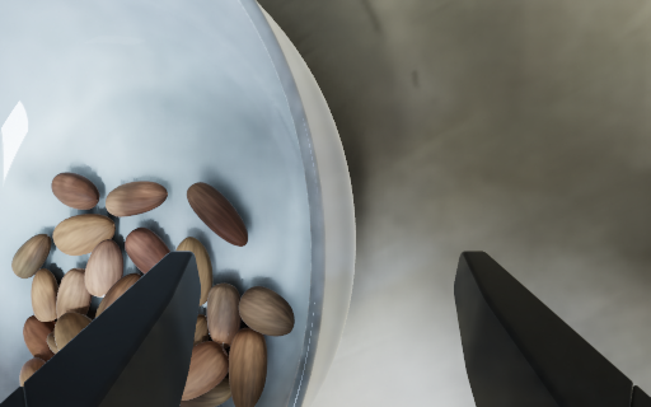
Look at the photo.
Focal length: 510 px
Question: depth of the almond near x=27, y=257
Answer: About 18.9 centimetres

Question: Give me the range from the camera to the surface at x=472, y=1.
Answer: About 15.1 centimetres

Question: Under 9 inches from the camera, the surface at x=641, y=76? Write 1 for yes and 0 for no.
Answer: 1

